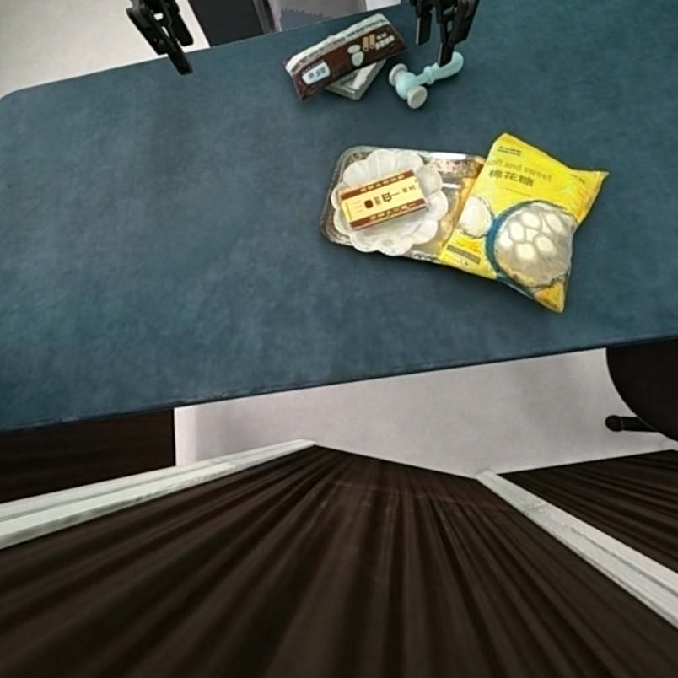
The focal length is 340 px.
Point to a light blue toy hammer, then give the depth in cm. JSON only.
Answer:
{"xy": [413, 93], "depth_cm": 53.0}

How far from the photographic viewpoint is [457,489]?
31.65 inches

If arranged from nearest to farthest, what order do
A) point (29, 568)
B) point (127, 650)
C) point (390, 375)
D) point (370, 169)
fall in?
point (127, 650), point (29, 568), point (390, 375), point (370, 169)

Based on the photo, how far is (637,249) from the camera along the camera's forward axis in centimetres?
45.4

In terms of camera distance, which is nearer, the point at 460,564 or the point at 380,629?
the point at 380,629

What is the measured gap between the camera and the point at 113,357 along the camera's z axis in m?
0.538

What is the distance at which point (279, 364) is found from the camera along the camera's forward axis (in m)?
0.495

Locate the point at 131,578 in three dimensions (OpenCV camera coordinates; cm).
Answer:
(-13.5, 15.5, 23.5)

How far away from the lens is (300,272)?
1.717 ft

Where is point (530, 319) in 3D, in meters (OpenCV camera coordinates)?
(0.266, -0.030, 0.455)

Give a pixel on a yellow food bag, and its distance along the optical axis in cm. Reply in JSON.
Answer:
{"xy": [523, 240], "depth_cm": 42.0}

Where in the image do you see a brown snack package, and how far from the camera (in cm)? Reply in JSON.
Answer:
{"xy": [357, 42], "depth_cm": 56.4}

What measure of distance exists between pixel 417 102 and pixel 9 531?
709 millimetres

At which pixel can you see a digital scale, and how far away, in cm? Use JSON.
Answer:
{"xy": [361, 77], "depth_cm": 57.2}

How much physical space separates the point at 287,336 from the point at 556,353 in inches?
14.81

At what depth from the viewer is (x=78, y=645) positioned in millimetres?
173

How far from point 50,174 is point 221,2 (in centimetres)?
53.1

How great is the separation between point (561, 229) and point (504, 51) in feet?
1.285

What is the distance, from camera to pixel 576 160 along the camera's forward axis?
49.6 centimetres

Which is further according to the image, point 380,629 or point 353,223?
point 353,223

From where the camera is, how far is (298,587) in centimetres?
26.1
